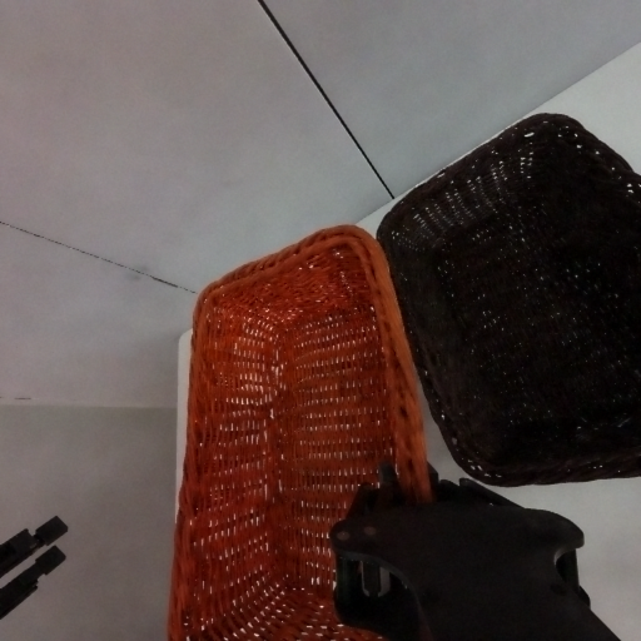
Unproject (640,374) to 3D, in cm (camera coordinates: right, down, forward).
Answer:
(28.2, 4.8, 26.2)

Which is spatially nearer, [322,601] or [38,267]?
[322,601]

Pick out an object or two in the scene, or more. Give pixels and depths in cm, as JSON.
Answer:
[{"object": "orange basket", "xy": [289, 279], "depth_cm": 25.8}, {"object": "dark brown basket", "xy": [606, 199], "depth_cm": 24.2}]

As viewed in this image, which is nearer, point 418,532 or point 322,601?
point 418,532

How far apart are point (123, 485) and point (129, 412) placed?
10.87 inches

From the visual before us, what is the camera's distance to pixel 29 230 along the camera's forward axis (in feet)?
1.333

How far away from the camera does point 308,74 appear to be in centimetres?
30.5

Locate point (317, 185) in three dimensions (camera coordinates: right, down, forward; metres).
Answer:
(-0.004, -0.192, 0.423)

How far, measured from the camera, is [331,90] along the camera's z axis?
320 mm

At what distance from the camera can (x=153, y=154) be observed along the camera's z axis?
0.346m

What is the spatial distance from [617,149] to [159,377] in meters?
1.135

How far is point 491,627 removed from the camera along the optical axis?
0.238ft

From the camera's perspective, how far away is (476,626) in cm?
7.3

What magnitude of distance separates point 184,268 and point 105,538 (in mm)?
1132

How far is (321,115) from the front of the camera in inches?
13.41

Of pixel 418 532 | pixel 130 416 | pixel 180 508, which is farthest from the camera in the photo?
pixel 130 416

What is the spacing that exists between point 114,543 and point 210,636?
47.93 inches

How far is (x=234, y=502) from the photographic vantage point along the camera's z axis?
26.7cm
